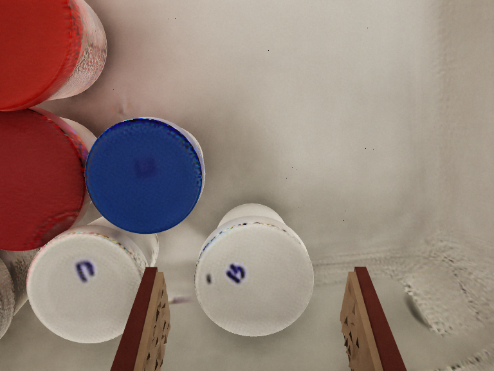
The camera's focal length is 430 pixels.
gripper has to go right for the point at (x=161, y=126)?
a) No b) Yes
a
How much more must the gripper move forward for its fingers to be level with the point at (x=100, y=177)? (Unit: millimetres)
28 mm
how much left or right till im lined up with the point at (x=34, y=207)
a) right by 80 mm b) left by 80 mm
b
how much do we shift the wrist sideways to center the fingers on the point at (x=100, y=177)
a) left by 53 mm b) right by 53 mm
a
